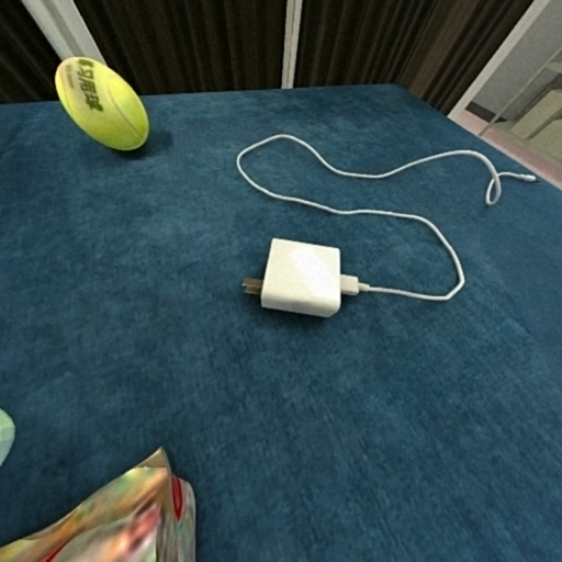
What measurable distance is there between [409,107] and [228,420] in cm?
54.3

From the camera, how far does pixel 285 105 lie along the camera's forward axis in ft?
0.92

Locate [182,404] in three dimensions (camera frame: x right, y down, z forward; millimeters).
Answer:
(-58, 73, 99)

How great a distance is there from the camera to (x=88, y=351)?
107 millimetres

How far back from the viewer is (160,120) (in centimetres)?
23.3

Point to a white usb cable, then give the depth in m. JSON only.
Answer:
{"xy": [448, 295], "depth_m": 0.132}

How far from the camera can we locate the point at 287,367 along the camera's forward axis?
112 mm

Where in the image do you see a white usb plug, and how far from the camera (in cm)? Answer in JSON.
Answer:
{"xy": [350, 283], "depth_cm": 12.3}

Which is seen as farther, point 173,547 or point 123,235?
point 123,235

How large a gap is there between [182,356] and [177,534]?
0.233 ft

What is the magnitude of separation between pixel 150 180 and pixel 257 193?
0.374 feet

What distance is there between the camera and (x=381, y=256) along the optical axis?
0.520ft

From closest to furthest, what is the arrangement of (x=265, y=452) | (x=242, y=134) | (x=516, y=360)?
(x=265, y=452) < (x=516, y=360) < (x=242, y=134)

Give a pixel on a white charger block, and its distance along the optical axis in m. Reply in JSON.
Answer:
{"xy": [302, 291], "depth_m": 0.107}

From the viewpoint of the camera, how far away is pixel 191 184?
18.1 centimetres

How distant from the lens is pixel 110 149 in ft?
0.64

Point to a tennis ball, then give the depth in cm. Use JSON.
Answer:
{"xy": [108, 100], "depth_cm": 15.1}

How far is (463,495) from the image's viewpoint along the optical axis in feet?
0.30

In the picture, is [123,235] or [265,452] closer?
[265,452]

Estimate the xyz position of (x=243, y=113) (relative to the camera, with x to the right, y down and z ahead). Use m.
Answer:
(-0.058, -0.258, 0.258)

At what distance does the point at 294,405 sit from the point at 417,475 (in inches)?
2.98
